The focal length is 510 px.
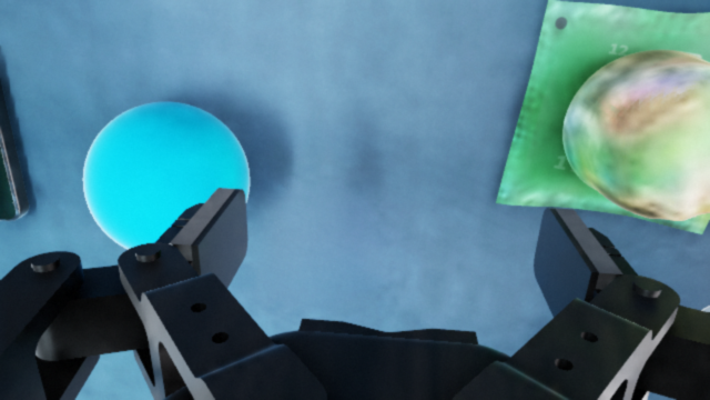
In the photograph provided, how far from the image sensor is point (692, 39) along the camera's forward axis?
19.9cm

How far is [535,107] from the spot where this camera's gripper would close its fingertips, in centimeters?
10.0

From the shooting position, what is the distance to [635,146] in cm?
17.0

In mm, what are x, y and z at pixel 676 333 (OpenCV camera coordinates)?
(61, 25, 96)

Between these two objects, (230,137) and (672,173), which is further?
(230,137)

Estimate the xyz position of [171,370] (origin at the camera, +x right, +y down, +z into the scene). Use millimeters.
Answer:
(-32, 30, 89)

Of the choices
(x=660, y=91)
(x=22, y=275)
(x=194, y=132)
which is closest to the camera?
(x=22, y=275)

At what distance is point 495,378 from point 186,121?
0.16 meters

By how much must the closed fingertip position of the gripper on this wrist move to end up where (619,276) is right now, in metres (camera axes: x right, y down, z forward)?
(0.044, 0.010, -0.049)

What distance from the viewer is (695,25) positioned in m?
0.20

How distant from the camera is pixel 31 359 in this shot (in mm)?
86

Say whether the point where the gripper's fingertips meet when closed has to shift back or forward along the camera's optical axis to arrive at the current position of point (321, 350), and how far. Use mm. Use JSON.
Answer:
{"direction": "back", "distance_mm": 72}

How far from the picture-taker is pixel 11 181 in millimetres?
241

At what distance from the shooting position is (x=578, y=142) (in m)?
0.20

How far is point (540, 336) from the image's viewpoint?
3.08 inches

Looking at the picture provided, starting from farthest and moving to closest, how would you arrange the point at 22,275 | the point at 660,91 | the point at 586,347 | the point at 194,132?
the point at 194,132
the point at 660,91
the point at 22,275
the point at 586,347

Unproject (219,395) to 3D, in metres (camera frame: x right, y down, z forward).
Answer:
(-0.017, 0.024, 0.062)

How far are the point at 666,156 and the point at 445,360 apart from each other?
0.13m

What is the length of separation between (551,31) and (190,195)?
0.15m

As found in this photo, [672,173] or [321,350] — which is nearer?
[321,350]

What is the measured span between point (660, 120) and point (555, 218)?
6.5 centimetres

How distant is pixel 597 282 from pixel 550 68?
12.5 cm

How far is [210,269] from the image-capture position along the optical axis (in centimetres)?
12.2

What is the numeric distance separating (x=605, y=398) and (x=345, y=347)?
0.127 ft

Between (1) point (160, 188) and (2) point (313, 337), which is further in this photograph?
(1) point (160, 188)

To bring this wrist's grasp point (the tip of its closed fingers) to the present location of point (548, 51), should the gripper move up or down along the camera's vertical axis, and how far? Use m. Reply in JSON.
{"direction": "up", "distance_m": 0.066}

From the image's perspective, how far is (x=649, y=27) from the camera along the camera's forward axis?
0.20m
